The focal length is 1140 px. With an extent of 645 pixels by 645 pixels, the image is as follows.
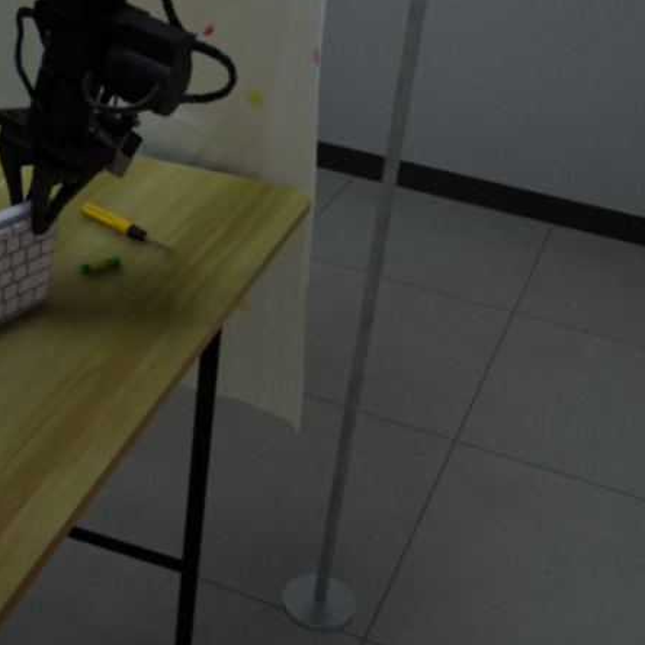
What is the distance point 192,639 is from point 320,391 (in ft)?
2.483

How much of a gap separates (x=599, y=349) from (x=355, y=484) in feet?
2.769

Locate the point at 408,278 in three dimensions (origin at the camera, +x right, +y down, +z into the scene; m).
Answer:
(0.215, -0.114, 2.903)

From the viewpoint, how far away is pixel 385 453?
88.25 inches

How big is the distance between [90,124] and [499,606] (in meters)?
1.222

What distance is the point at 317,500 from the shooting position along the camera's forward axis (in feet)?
6.856

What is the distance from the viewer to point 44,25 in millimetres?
966

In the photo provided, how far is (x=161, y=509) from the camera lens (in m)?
2.009

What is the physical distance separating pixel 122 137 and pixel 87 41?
0.137 metres

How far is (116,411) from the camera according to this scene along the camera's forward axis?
0.982m

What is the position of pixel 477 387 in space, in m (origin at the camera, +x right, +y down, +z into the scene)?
(0.330, 0.138, 2.497)

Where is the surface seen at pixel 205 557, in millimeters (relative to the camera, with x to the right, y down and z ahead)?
(-199, 395, 1919)

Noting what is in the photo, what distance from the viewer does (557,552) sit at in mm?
2057

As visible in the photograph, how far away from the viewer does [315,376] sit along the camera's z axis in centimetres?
244.8

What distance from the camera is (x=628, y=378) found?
261.1 cm

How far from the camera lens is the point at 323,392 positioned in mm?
2398

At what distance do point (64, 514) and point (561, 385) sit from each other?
6.018ft
